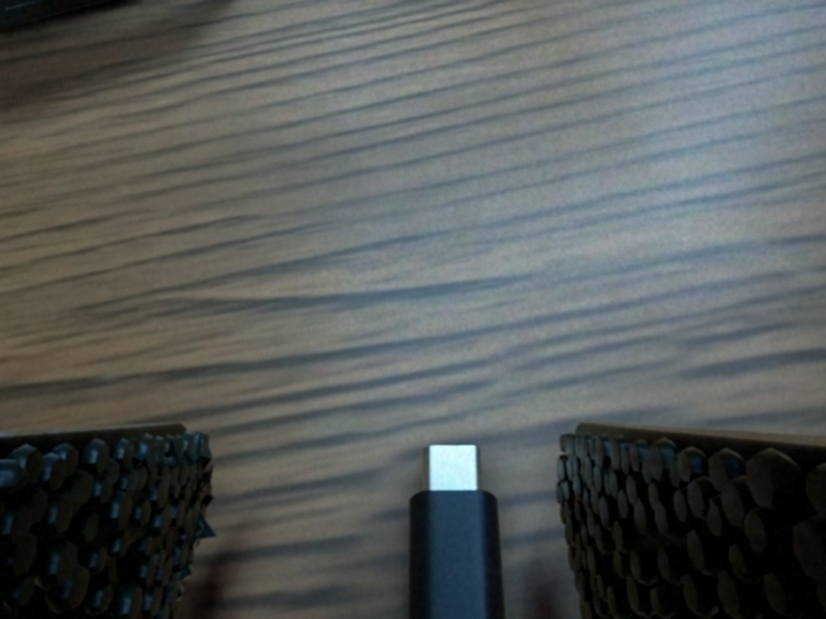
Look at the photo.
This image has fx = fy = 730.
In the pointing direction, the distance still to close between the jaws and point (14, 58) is 4.5 inches.
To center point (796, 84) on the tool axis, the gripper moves 3.5 inches to the right and 1.9 inches up.
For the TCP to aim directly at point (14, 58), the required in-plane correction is 3.7 inches to the left and 2.1 inches up.
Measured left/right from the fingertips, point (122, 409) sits 1.7 inches to the left.
